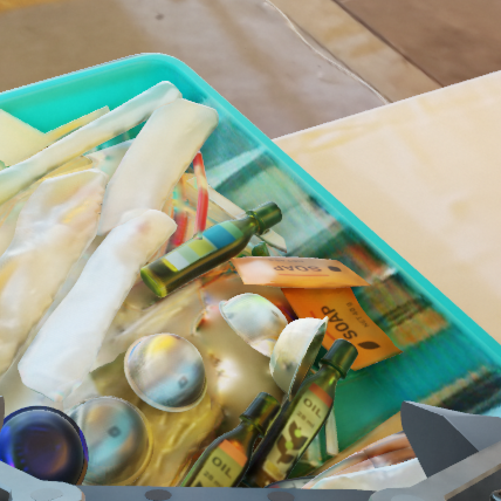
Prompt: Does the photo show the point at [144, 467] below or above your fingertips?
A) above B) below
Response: B

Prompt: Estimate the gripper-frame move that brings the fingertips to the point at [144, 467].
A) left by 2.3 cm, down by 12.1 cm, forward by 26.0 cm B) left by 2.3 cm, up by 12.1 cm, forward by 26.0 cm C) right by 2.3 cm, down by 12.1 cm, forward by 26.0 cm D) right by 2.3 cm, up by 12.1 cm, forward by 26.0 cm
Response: A

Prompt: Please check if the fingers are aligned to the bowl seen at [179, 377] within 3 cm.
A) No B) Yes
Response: A

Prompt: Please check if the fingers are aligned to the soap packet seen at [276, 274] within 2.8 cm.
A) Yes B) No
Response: B

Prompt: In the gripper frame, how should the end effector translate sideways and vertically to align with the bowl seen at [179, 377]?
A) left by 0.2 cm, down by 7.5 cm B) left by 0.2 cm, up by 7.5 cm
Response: A

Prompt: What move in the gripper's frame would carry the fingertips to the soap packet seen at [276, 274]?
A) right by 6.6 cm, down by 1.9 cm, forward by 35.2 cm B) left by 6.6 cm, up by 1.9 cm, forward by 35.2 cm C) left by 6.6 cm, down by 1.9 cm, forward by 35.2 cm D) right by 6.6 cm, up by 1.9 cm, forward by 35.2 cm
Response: A

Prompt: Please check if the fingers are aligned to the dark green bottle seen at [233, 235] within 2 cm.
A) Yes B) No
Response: B

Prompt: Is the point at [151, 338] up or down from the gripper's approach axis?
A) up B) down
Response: B

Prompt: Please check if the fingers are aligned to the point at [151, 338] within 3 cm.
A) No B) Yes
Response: A

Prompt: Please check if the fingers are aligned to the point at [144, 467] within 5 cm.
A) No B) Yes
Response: A

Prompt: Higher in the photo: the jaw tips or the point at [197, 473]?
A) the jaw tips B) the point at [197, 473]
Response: A

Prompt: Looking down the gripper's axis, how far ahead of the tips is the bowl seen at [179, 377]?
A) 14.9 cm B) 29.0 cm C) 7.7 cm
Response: B

